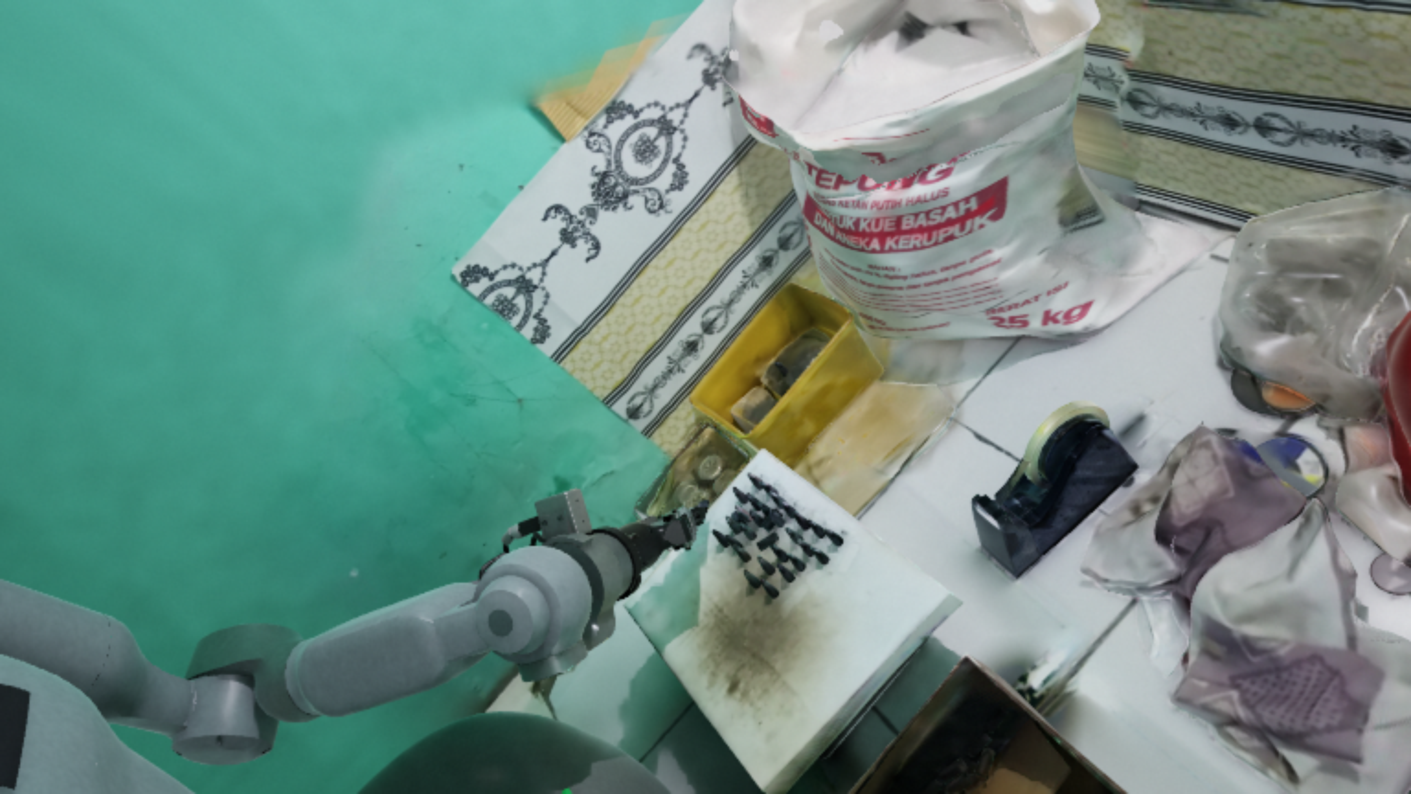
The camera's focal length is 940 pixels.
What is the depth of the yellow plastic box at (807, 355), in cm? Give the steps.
True size ≈ 21.1 cm
Edges: (731, 432), (851, 312)
Size in the image = sqrt((851 - 731)^2 + (432 - 312)^2) = 170 px
Depth = focal length * true size / size in the image = 940 * 21.1 / 170 = 116.7 cm
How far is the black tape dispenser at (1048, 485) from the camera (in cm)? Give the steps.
True size ≈ 17.7 cm
Edges: (985, 549), (1109, 425)
Size in the image = sqrt((1109 - 985)^2 + (549 - 425)^2) = 175 px
Depth = focal length * true size / size in the image = 940 * 17.7 / 175 = 95.1 cm
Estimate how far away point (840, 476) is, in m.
1.131
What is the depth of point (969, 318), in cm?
108.2
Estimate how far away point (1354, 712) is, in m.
0.699
